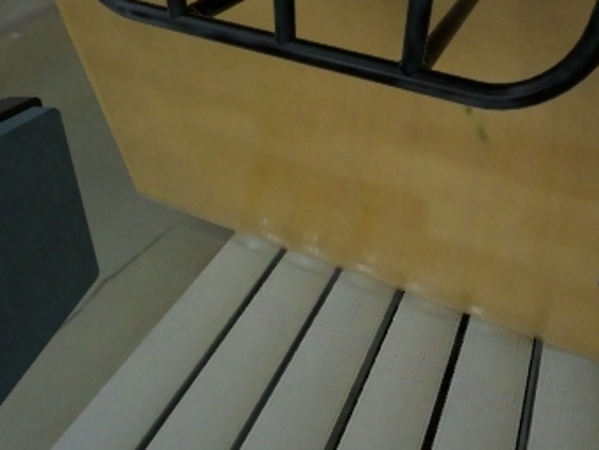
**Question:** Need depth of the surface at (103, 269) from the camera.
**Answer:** 0.72 meters

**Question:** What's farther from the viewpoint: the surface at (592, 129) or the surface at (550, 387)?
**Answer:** The surface at (550, 387)

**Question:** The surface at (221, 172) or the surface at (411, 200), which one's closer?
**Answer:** The surface at (411, 200)

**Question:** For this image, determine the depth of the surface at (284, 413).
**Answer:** 0.46 meters

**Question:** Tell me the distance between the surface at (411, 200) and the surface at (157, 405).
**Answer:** 0.31 meters

